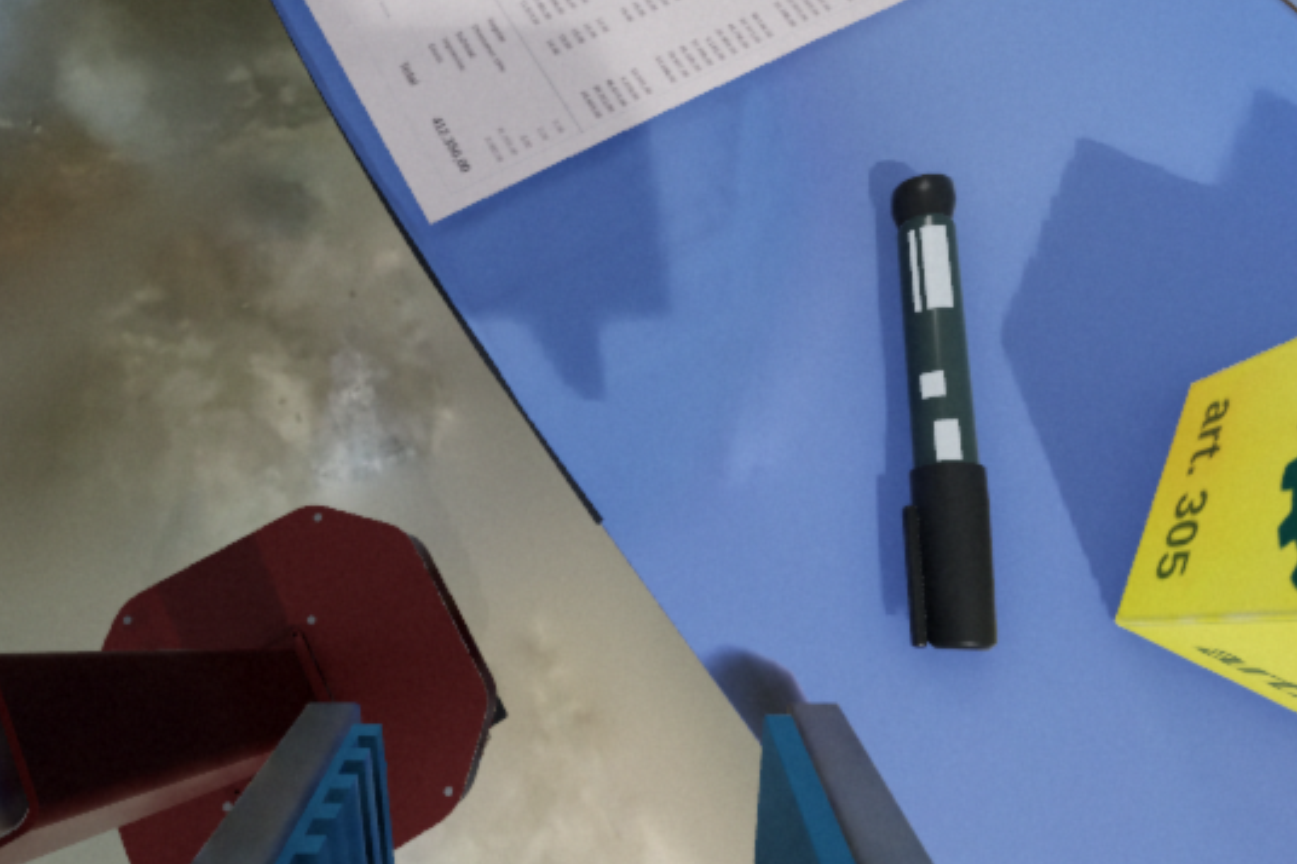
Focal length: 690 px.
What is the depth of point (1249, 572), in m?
0.148
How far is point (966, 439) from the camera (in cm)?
17.6
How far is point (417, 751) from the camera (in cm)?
99.0
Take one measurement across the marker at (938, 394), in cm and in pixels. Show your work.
Real span ≈ 13.0 cm
Opposite edges: (926, 174), (954, 650)
Span in the image = √((954 − 926)² + (650 − 174)²) = 477 px
